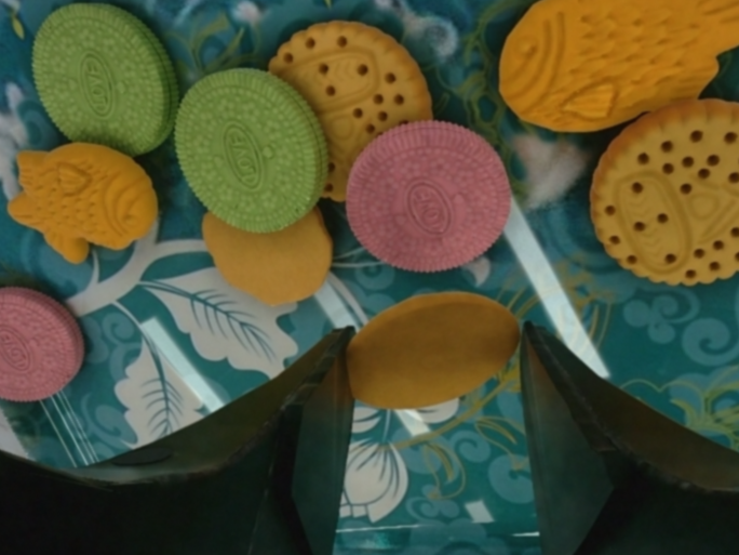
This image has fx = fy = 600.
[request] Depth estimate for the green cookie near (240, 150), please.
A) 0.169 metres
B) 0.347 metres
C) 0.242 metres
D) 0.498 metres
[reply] A) 0.169 metres
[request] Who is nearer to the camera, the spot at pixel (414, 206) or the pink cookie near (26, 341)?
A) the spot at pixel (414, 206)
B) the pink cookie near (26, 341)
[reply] A) the spot at pixel (414, 206)
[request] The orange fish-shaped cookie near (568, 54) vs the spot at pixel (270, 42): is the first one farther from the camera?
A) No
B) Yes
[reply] A) No
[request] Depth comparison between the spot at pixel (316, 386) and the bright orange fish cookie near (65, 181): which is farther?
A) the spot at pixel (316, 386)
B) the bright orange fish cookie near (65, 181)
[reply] B) the bright orange fish cookie near (65, 181)
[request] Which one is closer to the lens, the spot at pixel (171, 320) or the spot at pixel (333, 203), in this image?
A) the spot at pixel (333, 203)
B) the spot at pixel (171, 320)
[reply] A) the spot at pixel (333, 203)
